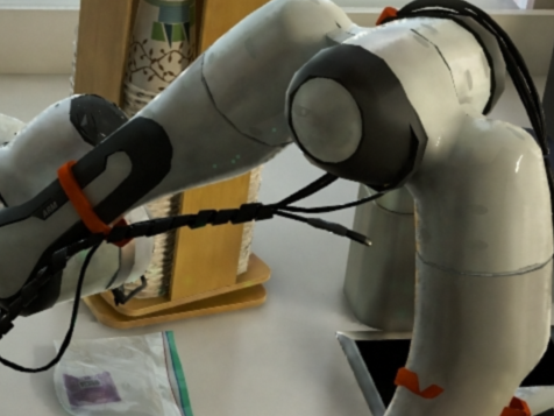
[INFO] 3D distance between the surface at [340, 312] and the clear zip bag at [132, 392] (m): 0.35
[INFO] lens-to-clear zip bag at [132, 392] distance (m): 2.31
[INFO] farther target (the surface at [35, 394], the surface at [475, 408]): surface at [35, 394]
[INFO] the surface at [296, 153] distance from viewpoint (m): 2.89
